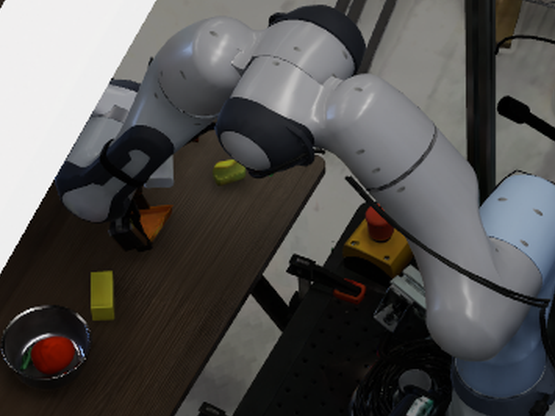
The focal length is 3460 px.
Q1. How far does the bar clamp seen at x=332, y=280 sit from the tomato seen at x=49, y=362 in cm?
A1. About 39 cm, straight-line.

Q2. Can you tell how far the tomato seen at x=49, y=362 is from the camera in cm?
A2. Its depth is about 451 cm.

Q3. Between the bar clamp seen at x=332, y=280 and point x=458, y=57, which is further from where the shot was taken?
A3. I'd go with point x=458, y=57.

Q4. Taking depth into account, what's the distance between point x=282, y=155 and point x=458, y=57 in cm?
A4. About 178 cm, straight-line.

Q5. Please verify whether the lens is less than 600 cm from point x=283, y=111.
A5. Yes

